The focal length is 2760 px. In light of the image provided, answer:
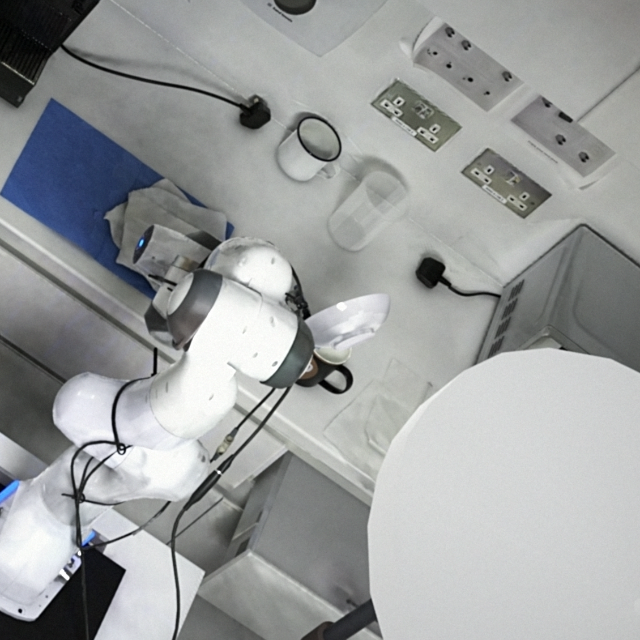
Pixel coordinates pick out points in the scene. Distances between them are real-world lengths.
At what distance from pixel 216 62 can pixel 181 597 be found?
0.993 meters

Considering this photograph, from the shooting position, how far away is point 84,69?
186.47 inches

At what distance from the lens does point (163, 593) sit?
175.91 inches

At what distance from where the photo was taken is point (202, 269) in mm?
3855

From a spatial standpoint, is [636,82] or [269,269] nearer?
[269,269]

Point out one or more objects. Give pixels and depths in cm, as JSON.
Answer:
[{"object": "white mug", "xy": [300, 148], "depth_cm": 484.3}, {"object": "clear plastic jug", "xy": [372, 203], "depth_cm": 489.4}]

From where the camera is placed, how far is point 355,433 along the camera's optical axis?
4670mm

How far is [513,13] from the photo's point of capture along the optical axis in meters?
4.258

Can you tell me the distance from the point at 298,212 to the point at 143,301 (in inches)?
16.99

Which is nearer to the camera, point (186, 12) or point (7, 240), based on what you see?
point (7, 240)

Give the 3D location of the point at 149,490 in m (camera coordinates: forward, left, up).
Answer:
(4.104, 0.254, -0.253)

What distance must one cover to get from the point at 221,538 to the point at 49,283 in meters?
0.617

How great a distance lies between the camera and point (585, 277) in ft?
15.763

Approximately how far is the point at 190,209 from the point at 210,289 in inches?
34.95

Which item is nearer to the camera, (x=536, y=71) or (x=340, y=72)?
(x=536, y=71)

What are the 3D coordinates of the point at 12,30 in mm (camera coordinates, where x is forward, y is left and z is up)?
(4575, 508, 478)

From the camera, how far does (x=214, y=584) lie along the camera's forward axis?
4579 millimetres

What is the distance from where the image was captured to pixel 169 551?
4.518m
